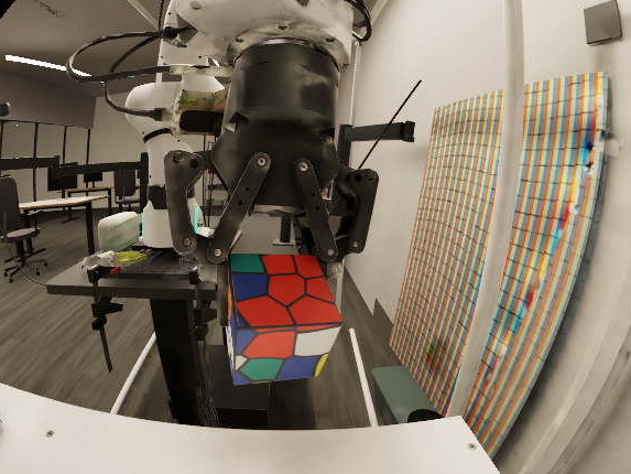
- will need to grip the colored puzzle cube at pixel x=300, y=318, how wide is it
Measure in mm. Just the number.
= 59
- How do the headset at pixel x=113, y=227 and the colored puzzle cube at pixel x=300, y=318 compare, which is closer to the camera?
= colored puzzle cube
